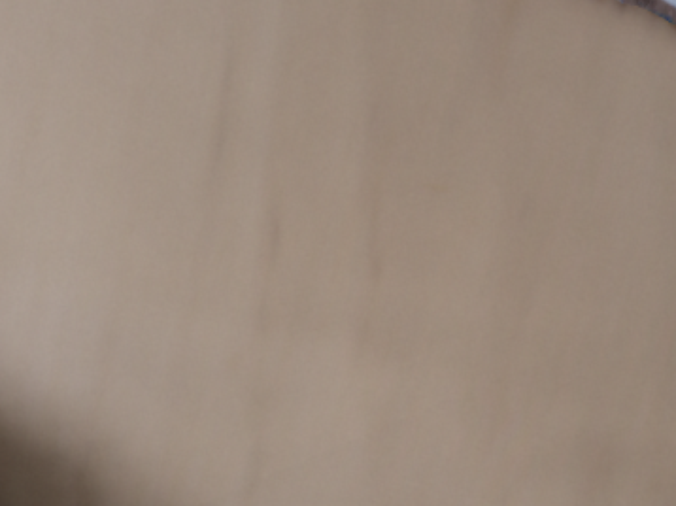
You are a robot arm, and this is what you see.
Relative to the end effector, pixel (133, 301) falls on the left.
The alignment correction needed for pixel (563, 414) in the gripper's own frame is 4.8 centimetres right and 3.0 centimetres down.
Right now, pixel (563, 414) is 9.5 centimetres from the gripper tips.
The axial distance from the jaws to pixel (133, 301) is 8.9 centimetres.
